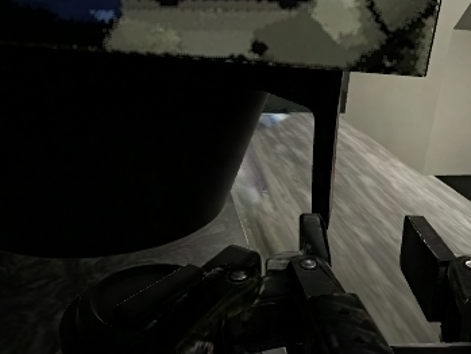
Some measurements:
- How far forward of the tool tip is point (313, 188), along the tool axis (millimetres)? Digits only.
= 31
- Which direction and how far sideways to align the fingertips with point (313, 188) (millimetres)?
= left: 15
